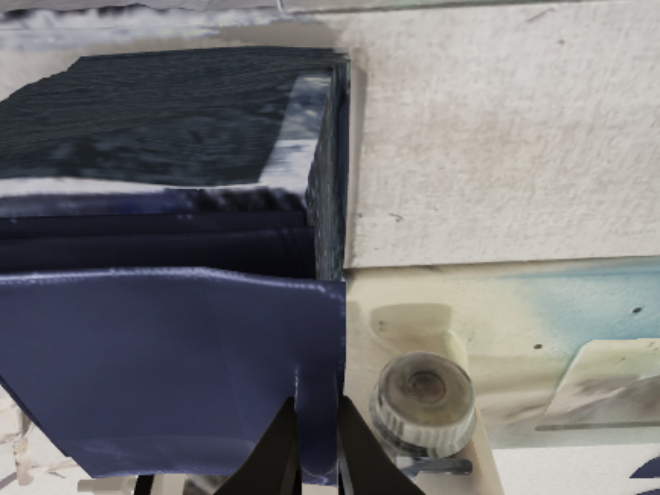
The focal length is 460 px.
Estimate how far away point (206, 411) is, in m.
0.130
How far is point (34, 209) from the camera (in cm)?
9.0
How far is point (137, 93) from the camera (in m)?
0.120
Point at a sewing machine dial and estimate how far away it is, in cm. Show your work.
Location: (433, 424)
Opposite edges: (368, 404), (475, 404)
Size in pixels = 475 - 368 = 107 px
Actual size ≈ 4.4 cm
Depth = focal length * actual size / size in pixels = 460 * 4.4 / 107 = 18.9 cm
